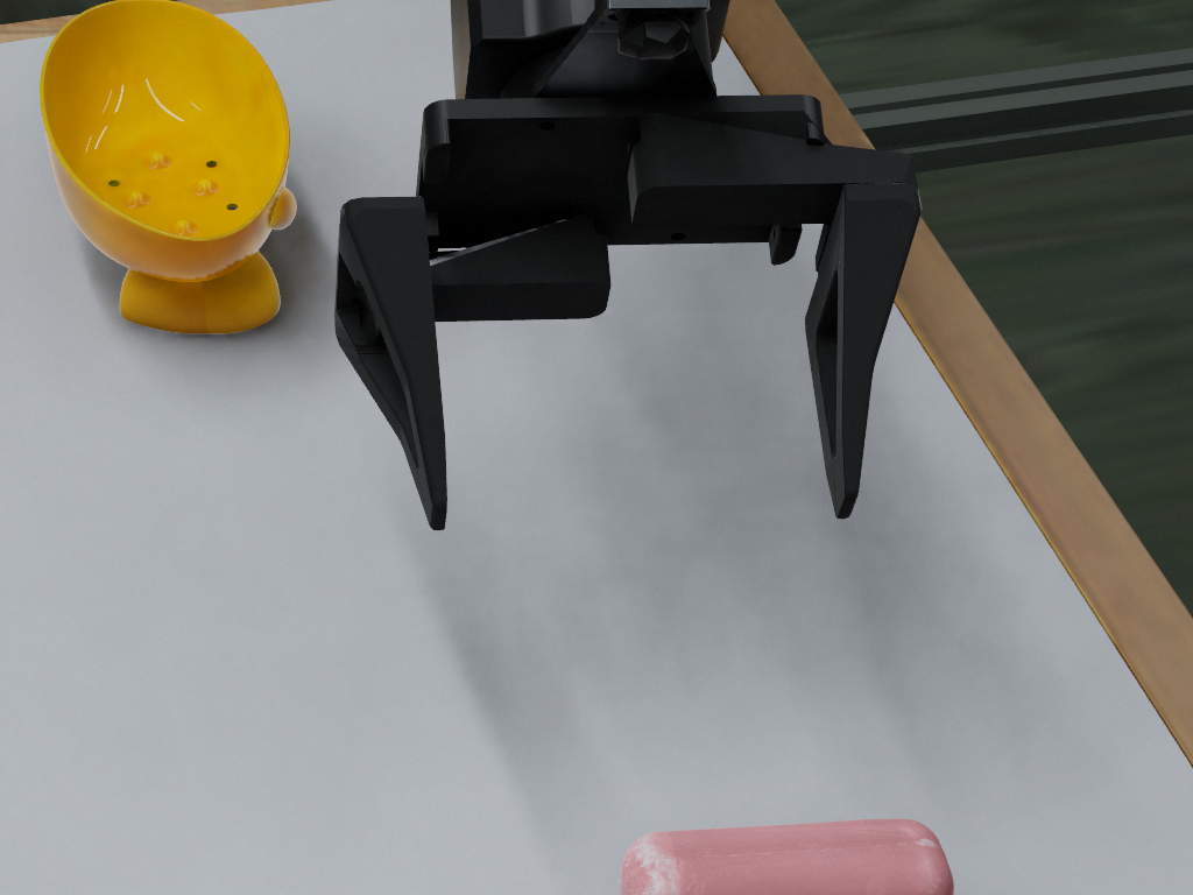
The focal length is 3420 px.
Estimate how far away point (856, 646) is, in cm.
95.5
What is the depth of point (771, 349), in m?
1.056
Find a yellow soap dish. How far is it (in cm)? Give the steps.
Pixel: (157, 205)
Edge pixels: (54, 177), (288, 156)
Size in pixels = √((288 - 54)² + (177 - 156)²) = 235 px
True size ≈ 7.1 cm
Depth = focal length · true size / size in pixels = 3420 · 7.1 / 235 = 103.3 cm
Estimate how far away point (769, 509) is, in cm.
99.8
